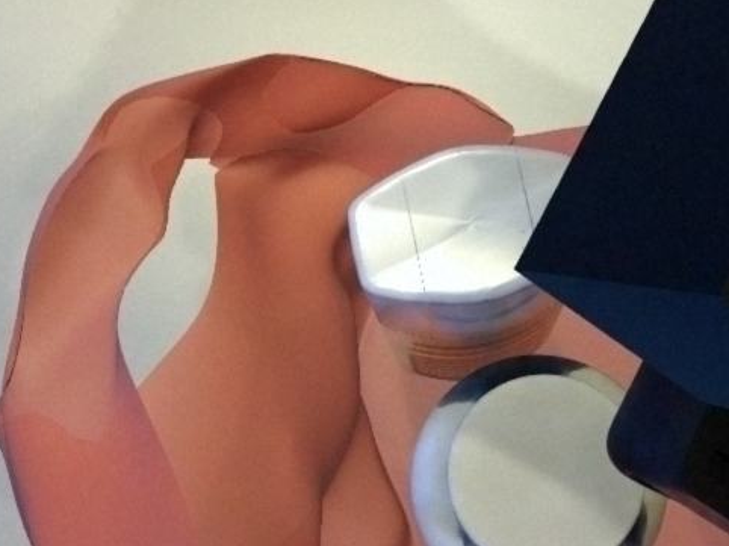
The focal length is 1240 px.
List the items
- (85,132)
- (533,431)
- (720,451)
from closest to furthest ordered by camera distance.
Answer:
1. (720,451)
2. (533,431)
3. (85,132)

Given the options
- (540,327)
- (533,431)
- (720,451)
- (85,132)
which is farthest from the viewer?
(85,132)

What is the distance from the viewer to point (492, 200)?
23.5 cm

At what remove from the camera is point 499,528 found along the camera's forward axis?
0.786 ft

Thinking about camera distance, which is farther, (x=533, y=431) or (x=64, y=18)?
(x=64, y=18)

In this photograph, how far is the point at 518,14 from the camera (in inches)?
14.61

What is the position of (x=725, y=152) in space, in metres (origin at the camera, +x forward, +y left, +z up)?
(0.089, -0.026, 0.009)

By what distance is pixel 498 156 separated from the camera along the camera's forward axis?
23.6 cm

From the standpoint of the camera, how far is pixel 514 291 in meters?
0.23

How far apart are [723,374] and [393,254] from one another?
0.14 metres

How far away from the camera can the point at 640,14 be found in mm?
368

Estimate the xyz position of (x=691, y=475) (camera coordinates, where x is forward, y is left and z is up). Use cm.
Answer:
(14.5, -3.9, -2.4)

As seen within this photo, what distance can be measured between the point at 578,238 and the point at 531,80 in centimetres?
27.5

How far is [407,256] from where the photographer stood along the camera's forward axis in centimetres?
23.4

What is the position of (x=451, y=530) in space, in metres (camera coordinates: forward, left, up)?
(0.260, -0.018, -0.054)

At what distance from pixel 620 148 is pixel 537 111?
0.880ft

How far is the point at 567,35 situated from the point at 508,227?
152 mm

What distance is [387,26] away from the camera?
37.4cm

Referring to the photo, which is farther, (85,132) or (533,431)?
(85,132)

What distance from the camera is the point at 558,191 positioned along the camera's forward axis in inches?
4.10

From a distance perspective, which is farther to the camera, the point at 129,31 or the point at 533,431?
the point at 129,31

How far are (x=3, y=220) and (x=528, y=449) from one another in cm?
19.4
